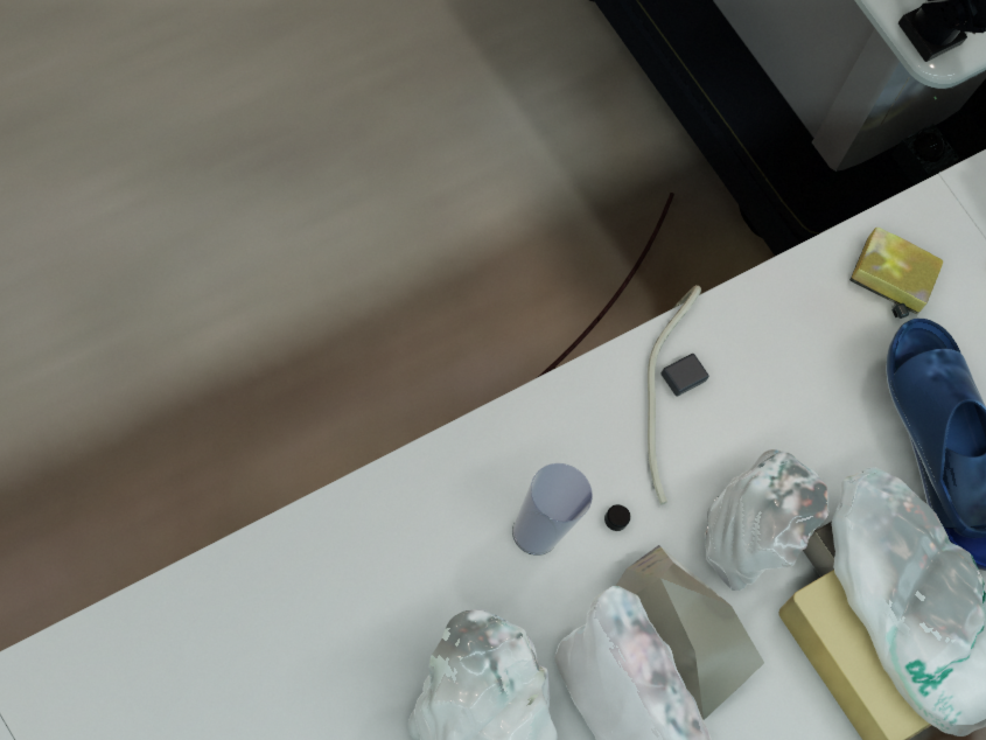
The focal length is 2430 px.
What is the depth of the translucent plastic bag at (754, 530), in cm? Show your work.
Physical size ~ 16.7 cm
Opposite edges: (717, 573), (810, 468)
Apparent size = sqrt((810 - 717)**2 + (573 - 468)**2) = 140 px
Distance = focal length * physical size / apparent size = 2430 * 16.7 / 140 = 289.9 cm
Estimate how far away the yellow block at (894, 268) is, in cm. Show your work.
Physical size ~ 10.1 cm
Opposite edges: (861, 252), (933, 288)
Apparent size = sqrt((933 - 861)**2 + (288 - 252)**2) = 80 px
Distance = focal length * physical size / apparent size = 2430 * 10.1 / 80 = 306.8 cm
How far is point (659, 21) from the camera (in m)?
3.935
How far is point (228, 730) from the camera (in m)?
2.659
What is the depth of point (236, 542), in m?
2.748
